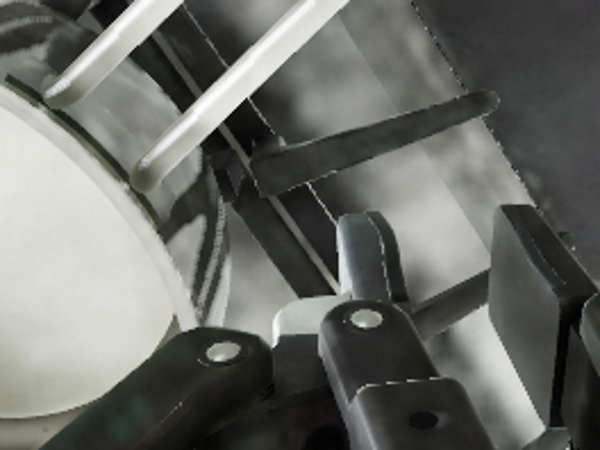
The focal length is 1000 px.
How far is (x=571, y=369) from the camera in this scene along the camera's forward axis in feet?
0.450

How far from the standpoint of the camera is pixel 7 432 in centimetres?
34.1

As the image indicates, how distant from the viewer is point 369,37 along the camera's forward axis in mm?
370

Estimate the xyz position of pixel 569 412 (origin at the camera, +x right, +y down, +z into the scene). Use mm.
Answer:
(37, 26, 138)

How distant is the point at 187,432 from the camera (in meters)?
0.109

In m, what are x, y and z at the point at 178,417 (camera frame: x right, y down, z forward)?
(-0.013, 0.021, 0.109)

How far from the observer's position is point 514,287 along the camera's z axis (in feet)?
0.524

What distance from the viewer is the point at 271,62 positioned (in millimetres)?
197

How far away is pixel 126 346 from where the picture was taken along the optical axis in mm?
328

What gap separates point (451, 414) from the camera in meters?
0.098

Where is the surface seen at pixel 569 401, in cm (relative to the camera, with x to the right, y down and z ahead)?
(3.7, 2.5, 13.8)

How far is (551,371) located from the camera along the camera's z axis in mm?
141
